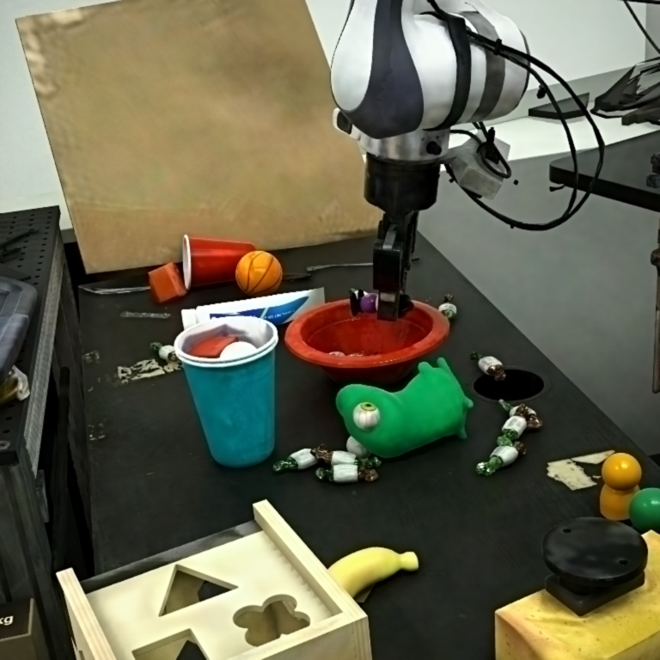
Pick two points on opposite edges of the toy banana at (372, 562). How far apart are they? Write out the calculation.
Real span ≈ 2.6 cm
Edges: (366, 549), (380, 580)
Span in the image = √((380 - 366)² + (580 - 549)²) = 34 px
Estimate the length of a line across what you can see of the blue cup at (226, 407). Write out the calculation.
Real span ≈ 14.3 cm
Edges: (226, 317), (226, 466)
Span in the image = 466 - 317 = 149 px
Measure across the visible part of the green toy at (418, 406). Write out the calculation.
Real span ≈ 11.6 cm
Edges: (346, 426), (463, 394)
Span in the image = √((463 - 346)² + (426 - 394)²) = 121 px
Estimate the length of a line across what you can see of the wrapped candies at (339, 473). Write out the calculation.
Real span ≈ 5.6 cm
Edges: (315, 473), (377, 473)
Span in the image = 377 - 315 = 62 px
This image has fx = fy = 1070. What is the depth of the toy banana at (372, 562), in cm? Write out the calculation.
Distance = focal length · real span / span in the image = 1070 · 2.6 / 34 = 81.8 cm
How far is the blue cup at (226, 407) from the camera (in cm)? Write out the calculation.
Distance = focal length · real span / span in the image = 1070 · 14.3 / 149 = 102.7 cm
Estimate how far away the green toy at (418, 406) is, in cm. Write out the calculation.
Distance = focal length · real span / span in the image = 1070 · 11.6 / 121 = 102.6 cm
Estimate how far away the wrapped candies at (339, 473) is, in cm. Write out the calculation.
Distance = focal length · real span / span in the image = 1070 · 5.6 / 62 = 96.6 cm
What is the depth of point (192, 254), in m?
1.413
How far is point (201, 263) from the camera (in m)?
1.416
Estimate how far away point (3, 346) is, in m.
0.989
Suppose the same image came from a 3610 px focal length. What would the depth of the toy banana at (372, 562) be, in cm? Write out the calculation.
Distance = focal length · real span / span in the image = 3610 · 2.6 / 34 = 276.1 cm
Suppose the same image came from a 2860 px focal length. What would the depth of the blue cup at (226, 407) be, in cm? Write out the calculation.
Distance = focal length · real span / span in the image = 2860 · 14.3 / 149 = 274.5 cm
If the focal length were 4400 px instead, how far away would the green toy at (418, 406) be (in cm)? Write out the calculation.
Distance = focal length · real span / span in the image = 4400 · 11.6 / 121 = 421.8 cm
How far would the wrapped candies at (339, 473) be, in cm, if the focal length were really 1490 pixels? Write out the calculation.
Distance = focal length · real span / span in the image = 1490 · 5.6 / 62 = 134.6 cm
